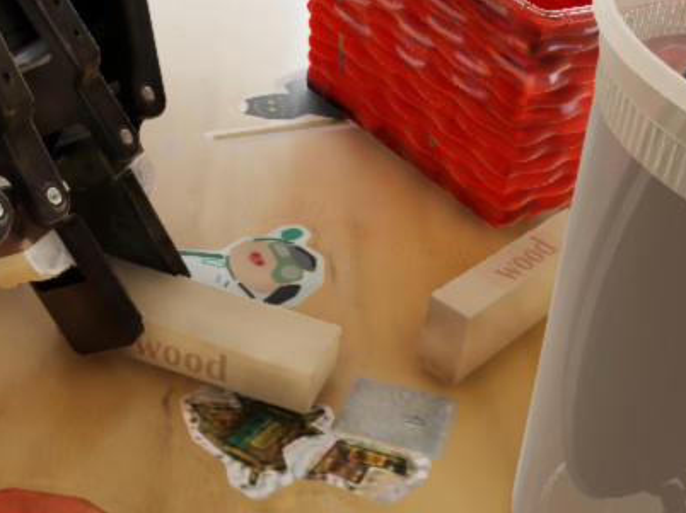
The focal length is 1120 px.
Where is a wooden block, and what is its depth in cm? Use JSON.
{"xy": [258, 363], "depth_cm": 29.3}
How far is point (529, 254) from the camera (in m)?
0.34
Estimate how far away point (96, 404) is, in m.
0.29
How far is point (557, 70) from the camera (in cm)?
36.4
